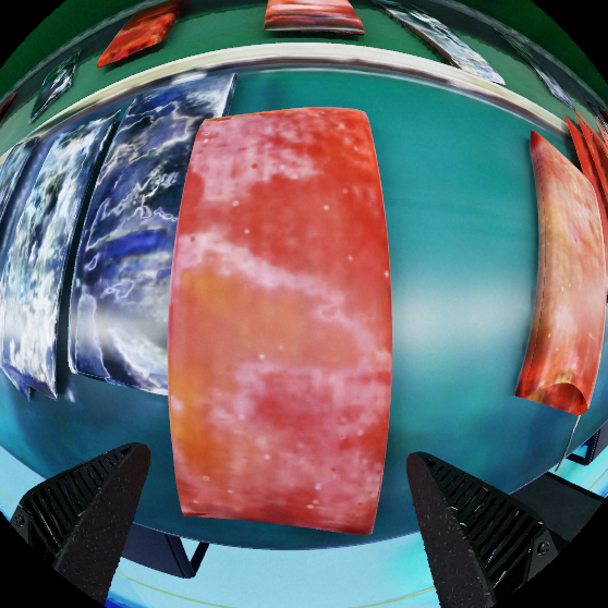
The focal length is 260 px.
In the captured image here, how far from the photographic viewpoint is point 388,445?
10.4 centimetres

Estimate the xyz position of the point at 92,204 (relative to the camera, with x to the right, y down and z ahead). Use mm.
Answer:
(-122, -55, 103)

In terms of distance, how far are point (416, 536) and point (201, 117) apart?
1.449 metres

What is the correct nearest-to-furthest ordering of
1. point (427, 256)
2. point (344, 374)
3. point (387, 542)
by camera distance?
point (344, 374) < point (427, 256) < point (387, 542)

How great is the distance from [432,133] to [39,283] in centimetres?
26.1

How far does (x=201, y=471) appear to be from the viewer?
0.269 feet

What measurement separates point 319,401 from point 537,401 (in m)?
0.146

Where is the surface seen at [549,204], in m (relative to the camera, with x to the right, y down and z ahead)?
(0.162, -0.062, 0.103)

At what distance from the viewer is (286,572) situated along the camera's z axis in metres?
0.714

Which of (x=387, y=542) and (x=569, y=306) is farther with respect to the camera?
(x=387, y=542)

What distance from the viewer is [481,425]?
10.5 centimetres

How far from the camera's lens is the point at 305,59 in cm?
12.3

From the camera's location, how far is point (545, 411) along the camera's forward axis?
4.17 inches

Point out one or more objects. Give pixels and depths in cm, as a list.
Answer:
- red streaked sleeve (282, 10): 11.7 cm
- cream guide rail (422, 65): 12.2 cm
- red flattened packet (148, 41): 11.8 cm
- thin marbled slab (462, 60): 12.9 cm
- red marbled sleeve (277, 228): 9.2 cm

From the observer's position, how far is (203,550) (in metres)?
0.418

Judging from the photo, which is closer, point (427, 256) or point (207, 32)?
point (427, 256)

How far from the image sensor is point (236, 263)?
0.090 m

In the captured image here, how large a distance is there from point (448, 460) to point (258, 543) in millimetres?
112
